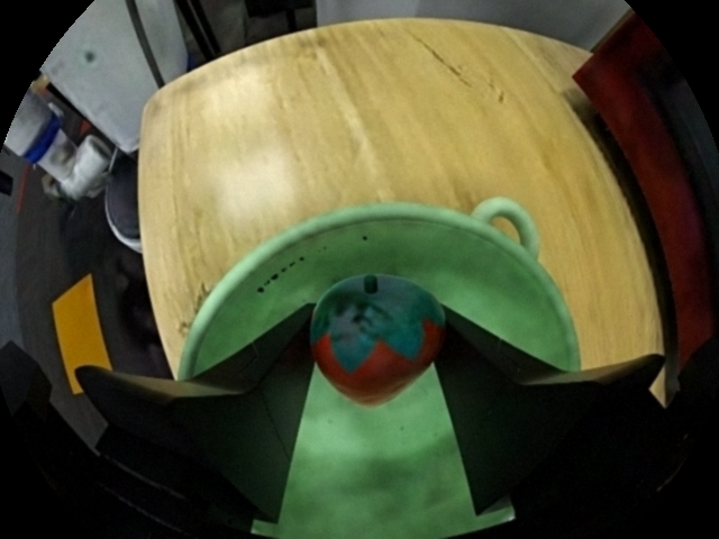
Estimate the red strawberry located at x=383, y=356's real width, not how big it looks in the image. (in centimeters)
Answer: 4.1 cm
